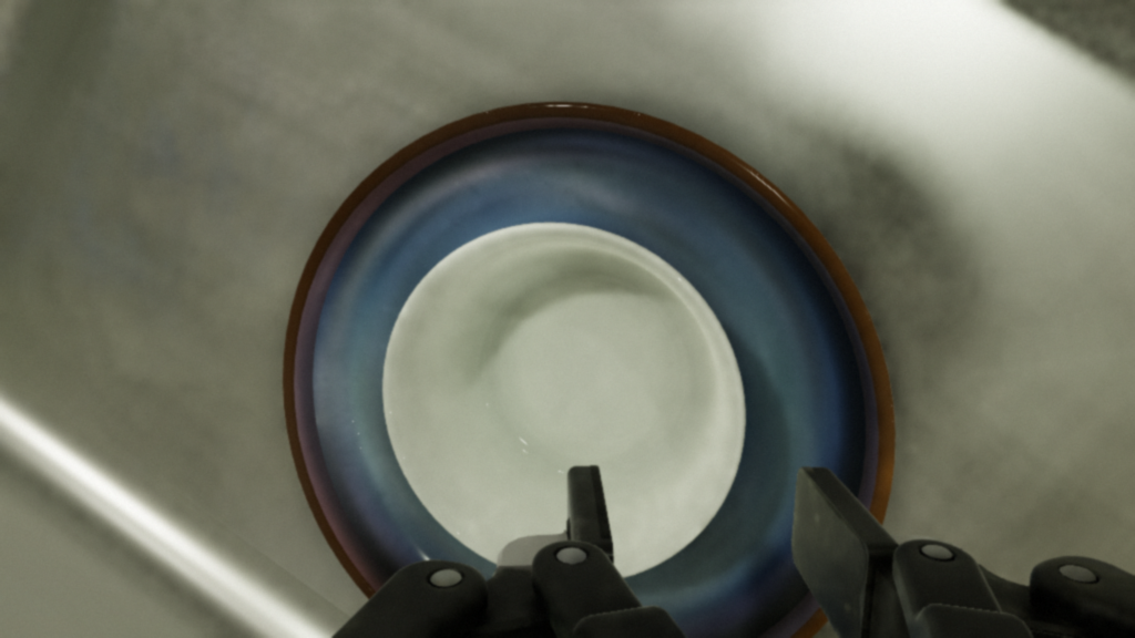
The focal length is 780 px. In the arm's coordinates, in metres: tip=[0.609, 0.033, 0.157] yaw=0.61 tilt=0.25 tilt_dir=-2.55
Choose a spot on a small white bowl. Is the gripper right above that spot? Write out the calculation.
Small white bowl: at (503, 371)
Going straight down, the gripper lands at: (716, 387)
Offset right in the picture ~ -0.079 m
Offset up in the picture ~ -0.005 m (as if seen from straight overhead; perspective puts the point's pixel above the landing spot)
Picture right, in the arm's axes = (cos(yaw), sin(yaw)) = (cos(0.61), sin(0.61)) = (0.820, 0.573)
Picture up, in the arm's axes = (-sin(yaw), cos(yaw)) = (-0.573, 0.820)
Move = offset right * picture right + offset up * picture up = -0.079 * (0.820, 0.573) + (-0.005) * (-0.573, 0.820) = (-0.062, -0.049) m
Goal = tip + move = (0.609, 0.033) + (-0.062, -0.049) = (0.547, -0.016) m
Distance to move = sqrt((-0.062)**2 + (-0.049)**2) = 0.079 m
Lined up (within 0.02 m)? 0.079 >= 0.02, so no
